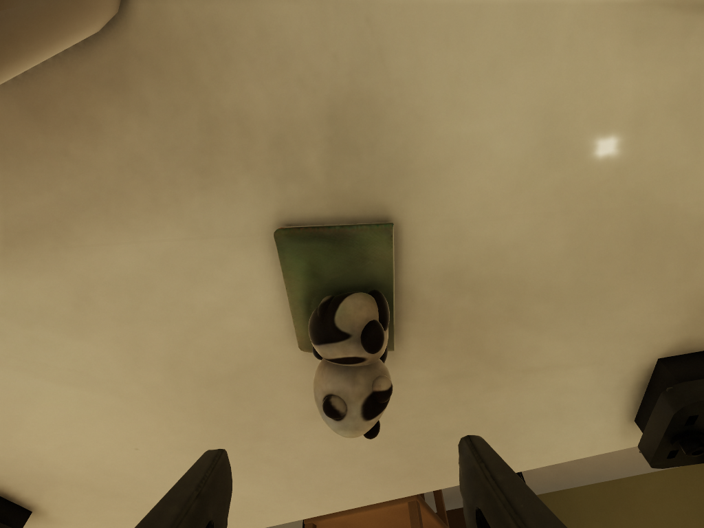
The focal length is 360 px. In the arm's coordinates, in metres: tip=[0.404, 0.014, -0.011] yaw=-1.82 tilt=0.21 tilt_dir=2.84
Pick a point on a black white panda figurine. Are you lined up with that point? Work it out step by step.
Black white panda figurine: at (362, 335)
Going straight down, the gripper lands at: (343, 331)
Error right in the image ≈ 0.008 m
Error up in the image ≈ -0.001 m
Image right, in the arm's axes = (cos(yaw), sin(yaw)) = (cos(-1.82), sin(-1.82)) = (-0.247, -0.969)
Image up, in the arm's axes = (-sin(yaw), cos(yaw)) = (0.969, -0.247)
Move = error right × image right + error up × image up = 0.008 × (-0.247, -0.969) + (-0.001) × (0.969, -0.247) = (-0.003, -0.008) m
Goal = tip + move = (0.404, 0.014) + (-0.003, -0.008) = (0.401, 0.006) m
Distance to move = √((-0.003)² + (-0.008)²) = 0.009 m
Lined up (within 0.02 m)? 0.009 < 0.02, so yes
